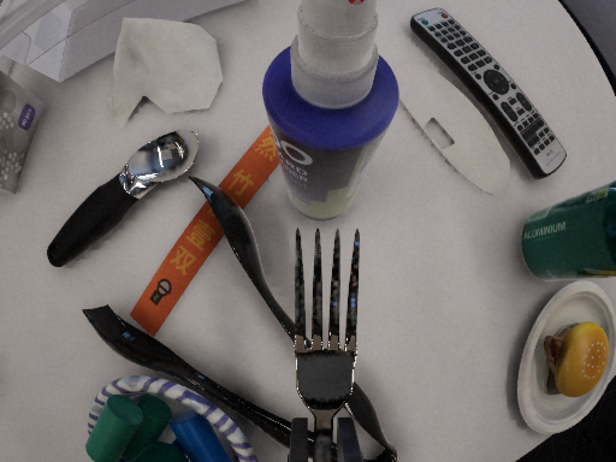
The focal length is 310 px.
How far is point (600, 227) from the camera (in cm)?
13.0
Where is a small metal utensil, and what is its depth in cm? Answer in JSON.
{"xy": [329, 385], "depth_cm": 10.7}
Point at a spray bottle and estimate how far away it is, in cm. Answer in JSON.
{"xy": [319, 94], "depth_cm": 8.9}
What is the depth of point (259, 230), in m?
0.234
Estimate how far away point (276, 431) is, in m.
0.185
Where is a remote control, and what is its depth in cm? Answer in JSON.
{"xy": [539, 138], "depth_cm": 22.1}
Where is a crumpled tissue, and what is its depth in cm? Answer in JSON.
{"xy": [176, 73], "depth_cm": 23.0}
